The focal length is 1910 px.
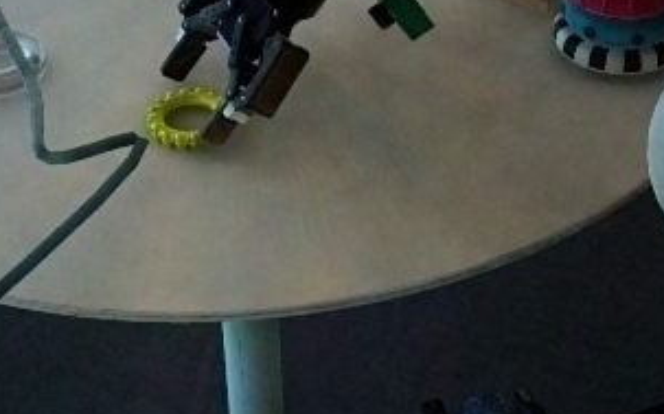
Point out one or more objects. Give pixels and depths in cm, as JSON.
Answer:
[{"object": "magenta ring", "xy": [599, 3], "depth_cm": 148.2}, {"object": "lime green bumpy ring", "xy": [169, 104], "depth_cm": 149.5}]

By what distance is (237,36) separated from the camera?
1433 mm

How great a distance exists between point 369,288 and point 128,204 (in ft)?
0.663

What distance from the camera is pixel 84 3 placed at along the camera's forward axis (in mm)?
1630

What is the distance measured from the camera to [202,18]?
147.7cm

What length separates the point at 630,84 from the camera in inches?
59.59

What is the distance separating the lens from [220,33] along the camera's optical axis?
1466 mm

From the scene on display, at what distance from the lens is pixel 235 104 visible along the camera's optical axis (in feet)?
4.676

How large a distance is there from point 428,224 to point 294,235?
0.318ft

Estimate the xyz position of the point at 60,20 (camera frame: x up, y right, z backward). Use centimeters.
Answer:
(15.8, -23.1, -161.0)

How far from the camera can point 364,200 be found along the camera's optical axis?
141.2 centimetres

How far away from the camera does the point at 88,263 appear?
1.365m

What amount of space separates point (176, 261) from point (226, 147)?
0.136 metres

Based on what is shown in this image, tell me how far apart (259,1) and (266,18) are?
20 mm

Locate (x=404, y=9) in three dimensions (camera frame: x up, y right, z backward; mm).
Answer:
(148, 54, -1437)
